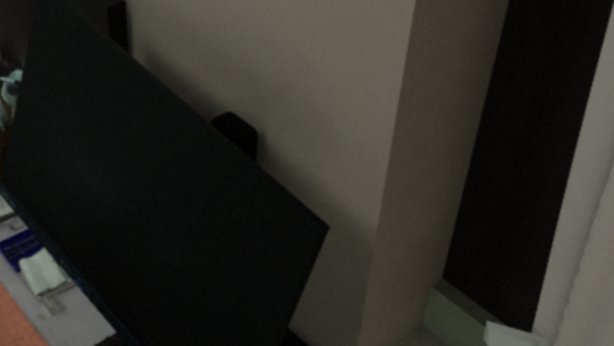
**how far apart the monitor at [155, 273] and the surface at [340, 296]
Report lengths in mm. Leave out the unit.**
261

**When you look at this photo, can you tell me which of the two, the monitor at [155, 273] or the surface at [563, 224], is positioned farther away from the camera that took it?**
monitor at [155, 273]

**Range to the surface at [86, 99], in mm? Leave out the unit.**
1189

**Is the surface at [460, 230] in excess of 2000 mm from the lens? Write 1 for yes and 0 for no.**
0

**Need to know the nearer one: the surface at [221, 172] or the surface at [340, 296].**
surface at [221, 172]

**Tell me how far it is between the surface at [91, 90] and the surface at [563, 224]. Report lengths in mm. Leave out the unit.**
586

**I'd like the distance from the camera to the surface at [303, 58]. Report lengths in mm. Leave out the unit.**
1106

